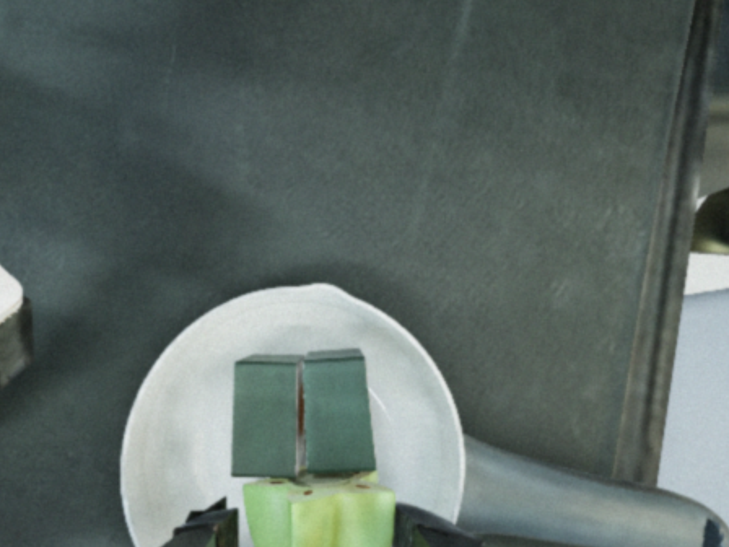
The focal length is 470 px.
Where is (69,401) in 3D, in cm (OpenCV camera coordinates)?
(-12.1, 5.2, 17.8)

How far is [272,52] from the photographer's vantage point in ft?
0.703

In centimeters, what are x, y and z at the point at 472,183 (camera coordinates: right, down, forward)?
(4.6, -4.0, 21.7)

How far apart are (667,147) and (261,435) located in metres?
0.219

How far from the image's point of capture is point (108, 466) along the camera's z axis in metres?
0.176

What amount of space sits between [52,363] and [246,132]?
12.9 centimetres

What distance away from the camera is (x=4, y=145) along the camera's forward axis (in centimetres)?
19.0

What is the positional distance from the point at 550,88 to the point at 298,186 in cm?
12.5

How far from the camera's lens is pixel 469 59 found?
227 mm

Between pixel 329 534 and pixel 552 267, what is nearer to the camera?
pixel 329 534

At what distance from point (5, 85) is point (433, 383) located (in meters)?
0.226

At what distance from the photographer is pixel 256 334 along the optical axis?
0.184 m

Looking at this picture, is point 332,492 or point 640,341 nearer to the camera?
point 332,492

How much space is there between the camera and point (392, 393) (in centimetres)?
19.0

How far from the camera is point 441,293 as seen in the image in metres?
0.207

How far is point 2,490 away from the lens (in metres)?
0.169

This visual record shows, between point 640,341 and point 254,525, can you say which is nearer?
point 254,525

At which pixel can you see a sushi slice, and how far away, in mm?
(270, 424), 149 mm
